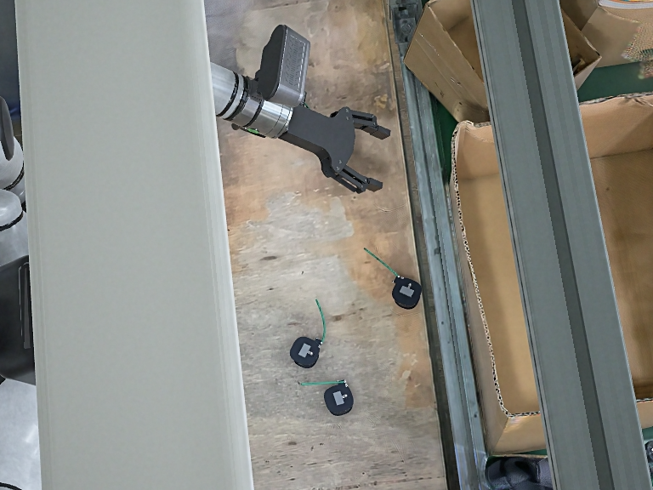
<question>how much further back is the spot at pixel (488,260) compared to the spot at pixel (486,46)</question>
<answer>1.37 m</answer>
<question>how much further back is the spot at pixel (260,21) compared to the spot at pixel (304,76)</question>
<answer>0.36 m</answer>
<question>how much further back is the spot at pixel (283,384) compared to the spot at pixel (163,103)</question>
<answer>1.30 m</answer>
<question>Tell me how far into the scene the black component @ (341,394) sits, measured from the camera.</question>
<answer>2.17 m</answer>
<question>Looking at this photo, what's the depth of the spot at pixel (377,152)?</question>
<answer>2.31 m</answer>
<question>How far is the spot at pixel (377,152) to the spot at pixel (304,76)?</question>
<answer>0.30 m</answer>
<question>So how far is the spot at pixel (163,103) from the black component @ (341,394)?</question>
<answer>1.30 m</answer>
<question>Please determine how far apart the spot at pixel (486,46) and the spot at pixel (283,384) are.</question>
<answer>1.38 m</answer>
